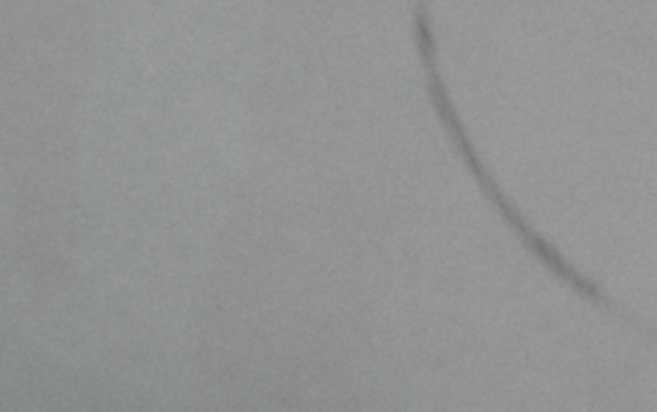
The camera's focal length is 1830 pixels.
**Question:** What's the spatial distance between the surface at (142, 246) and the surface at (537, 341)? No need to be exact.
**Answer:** 0.03 meters

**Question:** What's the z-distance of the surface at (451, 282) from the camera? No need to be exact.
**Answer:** 0.13 meters

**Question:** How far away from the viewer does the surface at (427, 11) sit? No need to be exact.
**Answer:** 0.13 meters

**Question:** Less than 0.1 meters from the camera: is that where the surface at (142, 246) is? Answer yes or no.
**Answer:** no

